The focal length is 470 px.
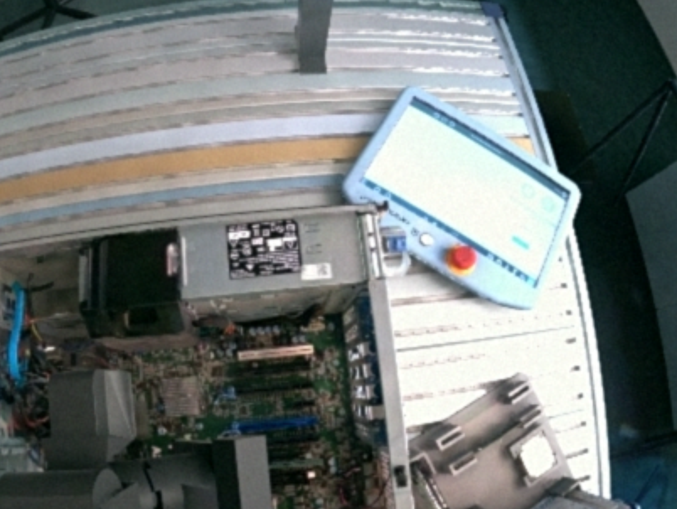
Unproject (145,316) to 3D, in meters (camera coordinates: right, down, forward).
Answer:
(-0.174, 0.053, 0.397)

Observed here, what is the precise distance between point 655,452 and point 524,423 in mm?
1426

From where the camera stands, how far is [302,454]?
0.49 meters

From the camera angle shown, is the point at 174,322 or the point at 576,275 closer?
the point at 174,322

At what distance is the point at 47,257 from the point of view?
408 millimetres

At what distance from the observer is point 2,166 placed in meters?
0.58

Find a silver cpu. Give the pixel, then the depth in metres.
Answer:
(534,455), 0.529 metres

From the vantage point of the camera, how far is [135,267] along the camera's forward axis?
0.39m

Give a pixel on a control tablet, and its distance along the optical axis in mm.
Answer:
(435,171), 608 mm

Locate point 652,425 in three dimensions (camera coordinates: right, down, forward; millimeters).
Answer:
(1214, 618, 1438)

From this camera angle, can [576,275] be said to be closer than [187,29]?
Yes

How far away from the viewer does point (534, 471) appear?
0.52 metres

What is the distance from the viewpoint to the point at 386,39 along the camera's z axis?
710mm

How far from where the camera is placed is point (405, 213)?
582mm

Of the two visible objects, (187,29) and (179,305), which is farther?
(187,29)

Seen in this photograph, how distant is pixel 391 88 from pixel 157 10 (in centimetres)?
41.2

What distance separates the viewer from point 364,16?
733mm

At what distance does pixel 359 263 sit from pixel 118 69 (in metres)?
0.52

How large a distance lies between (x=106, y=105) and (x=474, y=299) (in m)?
0.59
